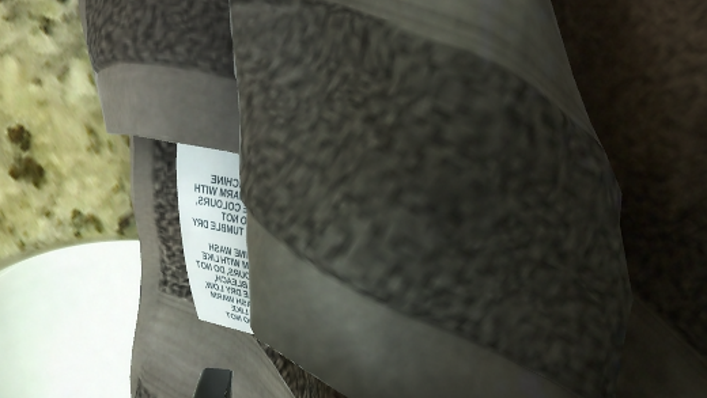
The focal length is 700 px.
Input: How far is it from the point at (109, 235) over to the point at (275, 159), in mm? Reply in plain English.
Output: I get 118 mm.
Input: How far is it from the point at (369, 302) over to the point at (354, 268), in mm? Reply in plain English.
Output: I get 6 mm.
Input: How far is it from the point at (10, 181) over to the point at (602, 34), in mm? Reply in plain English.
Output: I get 182 mm.
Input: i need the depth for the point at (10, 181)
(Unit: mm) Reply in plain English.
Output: Approximately 222 mm.
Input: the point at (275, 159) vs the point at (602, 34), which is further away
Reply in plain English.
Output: Probably the point at (602, 34).
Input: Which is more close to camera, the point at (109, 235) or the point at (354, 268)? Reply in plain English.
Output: Closer: the point at (354, 268)
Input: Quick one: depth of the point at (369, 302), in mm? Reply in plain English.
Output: It's 108 mm away.
